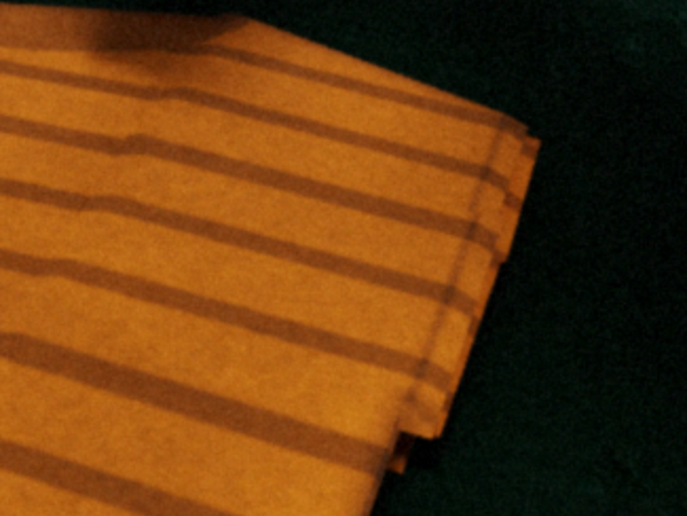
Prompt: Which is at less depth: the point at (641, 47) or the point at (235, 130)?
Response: The point at (235, 130)

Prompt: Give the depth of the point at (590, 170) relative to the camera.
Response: Approximately 430 millimeters

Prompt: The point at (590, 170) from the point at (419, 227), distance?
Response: Approximately 84 millimeters

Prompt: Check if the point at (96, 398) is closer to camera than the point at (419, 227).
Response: Yes

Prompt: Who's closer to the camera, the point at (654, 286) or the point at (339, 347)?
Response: The point at (339, 347)

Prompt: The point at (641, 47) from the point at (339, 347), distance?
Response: Approximately 208 millimeters

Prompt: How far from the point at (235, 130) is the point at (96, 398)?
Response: Approximately 101 millimeters

